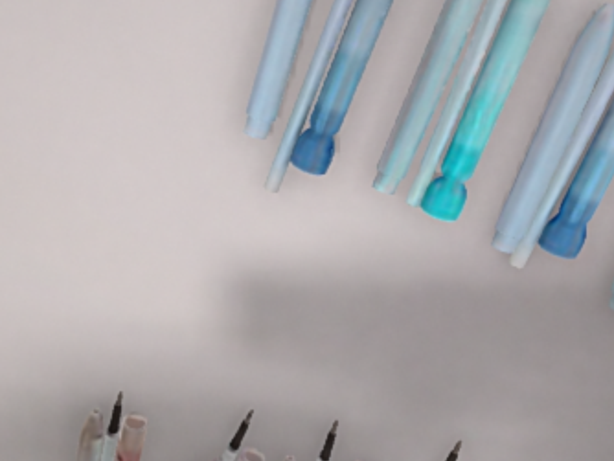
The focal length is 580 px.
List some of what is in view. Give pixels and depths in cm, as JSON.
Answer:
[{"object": "pen refill", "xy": [451, 114], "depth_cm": 19.8}]

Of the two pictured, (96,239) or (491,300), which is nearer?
(96,239)

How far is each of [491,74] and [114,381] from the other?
7.16 inches

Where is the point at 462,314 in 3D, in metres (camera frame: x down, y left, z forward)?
(0.033, -0.059, 0.237)

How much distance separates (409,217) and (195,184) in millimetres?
78

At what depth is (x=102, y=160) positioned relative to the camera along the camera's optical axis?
197mm

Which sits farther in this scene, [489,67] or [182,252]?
[182,252]

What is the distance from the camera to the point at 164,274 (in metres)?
0.218

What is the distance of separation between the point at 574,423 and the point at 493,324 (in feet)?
0.213

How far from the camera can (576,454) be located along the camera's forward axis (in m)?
0.272

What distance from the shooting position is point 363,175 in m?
0.209

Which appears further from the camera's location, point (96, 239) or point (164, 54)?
point (96, 239)

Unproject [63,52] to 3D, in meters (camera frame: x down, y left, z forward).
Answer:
(-0.058, 0.080, 0.181)

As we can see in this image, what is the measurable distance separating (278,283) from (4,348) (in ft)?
0.373

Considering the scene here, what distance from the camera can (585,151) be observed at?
21.4 centimetres

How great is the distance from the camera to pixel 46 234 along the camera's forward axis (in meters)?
0.206

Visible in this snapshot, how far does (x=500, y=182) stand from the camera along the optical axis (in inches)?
8.49

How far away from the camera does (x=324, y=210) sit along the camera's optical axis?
21.3cm
